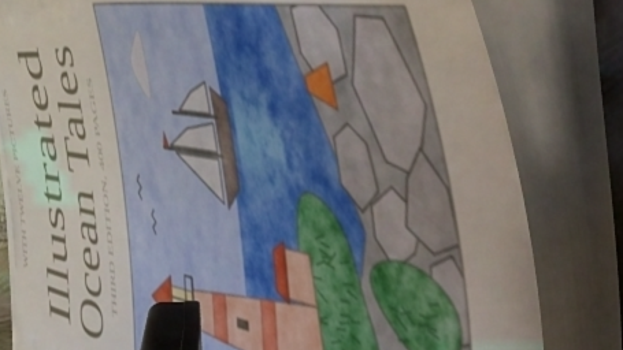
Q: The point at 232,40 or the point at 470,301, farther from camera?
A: the point at 232,40
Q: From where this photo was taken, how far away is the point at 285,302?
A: 0.237 metres
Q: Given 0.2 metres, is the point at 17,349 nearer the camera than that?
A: nope
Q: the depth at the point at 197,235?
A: 0.258 metres
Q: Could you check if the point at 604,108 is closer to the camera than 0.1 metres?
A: nope
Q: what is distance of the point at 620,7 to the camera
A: 0.228 metres
